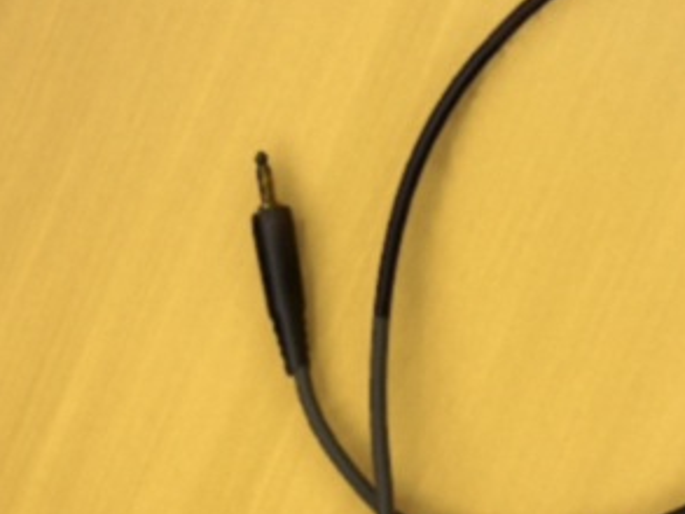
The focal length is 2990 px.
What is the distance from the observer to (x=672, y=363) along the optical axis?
0.63 m

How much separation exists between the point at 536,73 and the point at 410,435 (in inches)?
3.38

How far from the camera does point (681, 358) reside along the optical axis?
0.63 meters

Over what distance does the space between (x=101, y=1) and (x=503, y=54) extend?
129 mm

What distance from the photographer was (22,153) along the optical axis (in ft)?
2.50

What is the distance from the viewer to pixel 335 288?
27.21 inches

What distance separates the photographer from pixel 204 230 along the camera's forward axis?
719 mm

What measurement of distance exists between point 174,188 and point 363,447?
0.293 ft

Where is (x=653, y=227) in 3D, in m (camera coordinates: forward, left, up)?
(0.638, -0.066, 0.006)

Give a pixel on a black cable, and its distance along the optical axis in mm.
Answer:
(277,281), 690 mm

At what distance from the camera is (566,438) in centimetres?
64.5

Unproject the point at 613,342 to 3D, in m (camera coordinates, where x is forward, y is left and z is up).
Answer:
(0.640, -0.058, -0.018)

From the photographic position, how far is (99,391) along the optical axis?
73.4 cm

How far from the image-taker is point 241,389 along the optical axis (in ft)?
2.31
